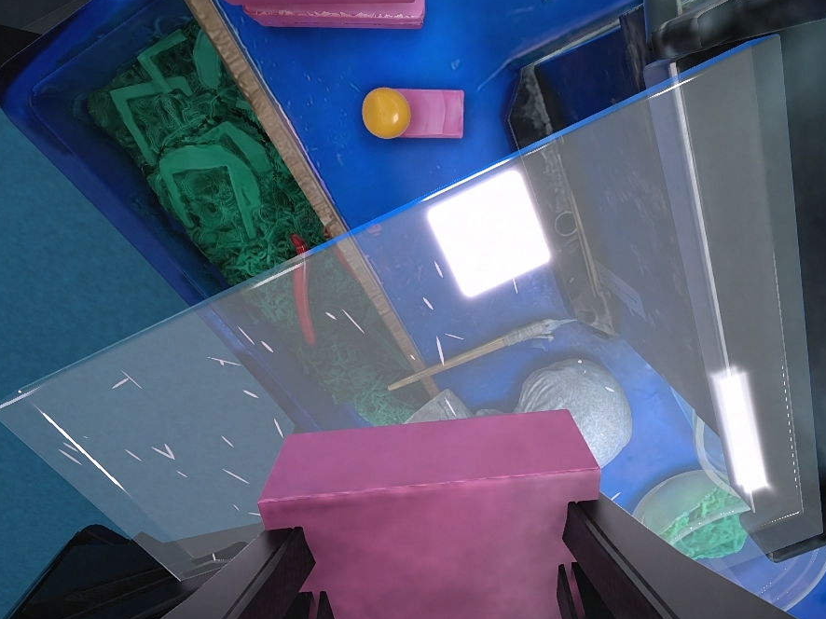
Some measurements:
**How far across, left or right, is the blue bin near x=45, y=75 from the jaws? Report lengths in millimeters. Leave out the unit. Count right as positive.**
-209

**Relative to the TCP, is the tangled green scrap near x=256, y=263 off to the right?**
No

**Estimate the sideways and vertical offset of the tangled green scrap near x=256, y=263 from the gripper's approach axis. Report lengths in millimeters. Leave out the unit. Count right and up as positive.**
-131, -19

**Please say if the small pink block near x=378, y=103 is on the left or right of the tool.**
left

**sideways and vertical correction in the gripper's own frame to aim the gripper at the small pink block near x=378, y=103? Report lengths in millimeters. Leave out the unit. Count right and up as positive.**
-19, 84

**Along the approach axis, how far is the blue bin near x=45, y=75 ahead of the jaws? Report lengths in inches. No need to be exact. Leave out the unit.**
9

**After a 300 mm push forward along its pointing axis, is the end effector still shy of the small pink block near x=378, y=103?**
No

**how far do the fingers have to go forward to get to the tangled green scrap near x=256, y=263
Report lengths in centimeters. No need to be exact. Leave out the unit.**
27

